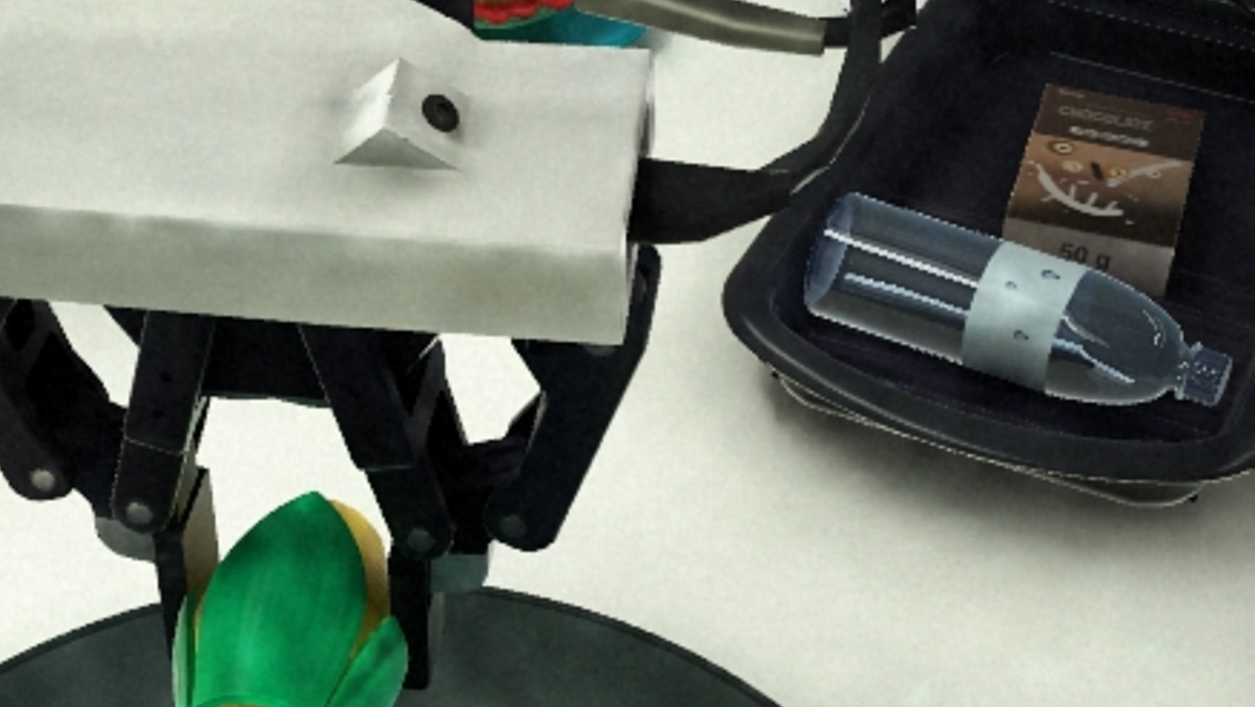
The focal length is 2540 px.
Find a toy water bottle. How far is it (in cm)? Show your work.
Position in the image: (871, 248)
Edge pixels: (812, 245), (1226, 383)
Apparent size = sqrt((1226 - 812)^2 + (383 - 245)^2) = 436 px
Real size ≈ 11.7 cm
Distance from the camera = focal length * real size / apparent size = 2540 * 11.7 / 436 = 68.2 cm
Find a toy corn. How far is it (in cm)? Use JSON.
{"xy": [311, 671], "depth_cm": 47.6}
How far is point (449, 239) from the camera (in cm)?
32.5
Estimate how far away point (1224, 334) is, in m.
0.723
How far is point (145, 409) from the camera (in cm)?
46.4
